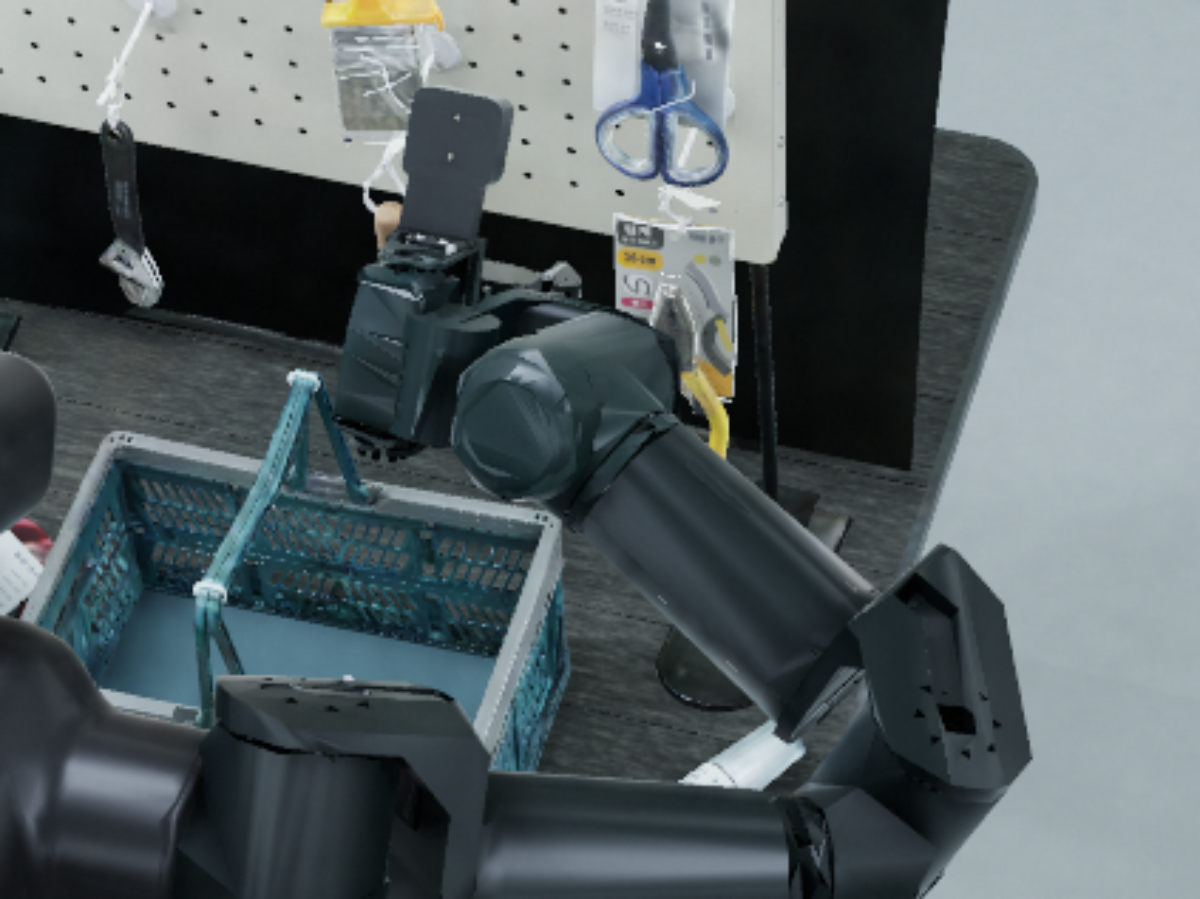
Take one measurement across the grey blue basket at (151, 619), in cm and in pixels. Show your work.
Physical size ≈ 31.1 cm
Edge pixels: (62, 522), (561, 593)
Size in the image = √((561 − 62)² + (593 − 522)²) = 504 px
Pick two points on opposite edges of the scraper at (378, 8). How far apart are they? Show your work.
Physical size ≈ 6.4 cm
Edge pixels: (324, 8), (439, 8)
Size in the image = 439 − 324 = 115 px
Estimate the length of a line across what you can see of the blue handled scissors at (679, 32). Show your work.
Physical size ≈ 7.5 cm
Edge pixels: (596, 28), (731, 35)
Size in the image = √((731 − 596)² + (35 − 28)²) = 135 px
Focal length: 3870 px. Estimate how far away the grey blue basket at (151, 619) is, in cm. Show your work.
Distance = focal length × physical size / size in the image = 3870 × 31.1 / 504 = 238.8 cm
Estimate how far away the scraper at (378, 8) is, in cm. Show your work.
Distance = focal length × physical size / size in the image = 3870 × 6.4 / 115 = 215.4 cm
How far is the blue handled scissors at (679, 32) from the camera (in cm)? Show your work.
Distance = focal length × physical size / size in the image = 3870 × 7.5 / 135 = 215.0 cm
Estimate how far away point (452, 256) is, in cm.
191.8
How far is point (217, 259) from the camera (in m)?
2.611
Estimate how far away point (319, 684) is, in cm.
165.5
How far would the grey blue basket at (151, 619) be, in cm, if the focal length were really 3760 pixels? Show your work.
Distance = focal length × physical size / size in the image = 3760 × 31.1 / 504 = 232.0 cm
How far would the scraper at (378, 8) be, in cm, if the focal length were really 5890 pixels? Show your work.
Distance = focal length × physical size / size in the image = 5890 × 6.4 / 115 = 327.8 cm
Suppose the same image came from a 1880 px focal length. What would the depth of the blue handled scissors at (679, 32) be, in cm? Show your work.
Distance = focal length × physical size / size in the image = 1880 × 7.5 / 135 = 104.4 cm
